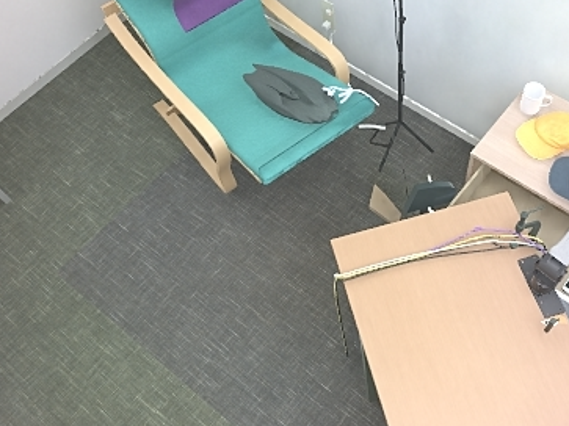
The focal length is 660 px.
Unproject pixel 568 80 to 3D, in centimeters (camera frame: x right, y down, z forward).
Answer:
(105.2, -49.3, 233.4)

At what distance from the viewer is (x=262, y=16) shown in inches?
120.65

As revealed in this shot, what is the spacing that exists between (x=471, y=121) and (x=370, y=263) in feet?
4.167

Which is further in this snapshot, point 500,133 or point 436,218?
point 500,133

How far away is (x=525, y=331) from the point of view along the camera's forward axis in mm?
1834

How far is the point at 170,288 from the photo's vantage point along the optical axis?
9.591 ft

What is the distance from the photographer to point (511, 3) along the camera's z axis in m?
2.263

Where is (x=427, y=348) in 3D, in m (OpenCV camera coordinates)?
(0.409, 0.390, 1.845)

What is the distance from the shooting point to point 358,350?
264.8cm

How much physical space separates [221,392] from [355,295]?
978 mm

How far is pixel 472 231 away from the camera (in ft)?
6.492

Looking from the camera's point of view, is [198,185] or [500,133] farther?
[198,185]

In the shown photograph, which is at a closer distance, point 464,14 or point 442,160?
point 464,14

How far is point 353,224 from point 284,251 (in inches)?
13.06

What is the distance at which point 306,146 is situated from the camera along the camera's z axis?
8.319 ft

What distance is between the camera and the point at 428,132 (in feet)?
10.264

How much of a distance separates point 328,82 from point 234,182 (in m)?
0.637

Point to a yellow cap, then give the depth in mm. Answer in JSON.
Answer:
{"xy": [538, 140], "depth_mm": 2215}
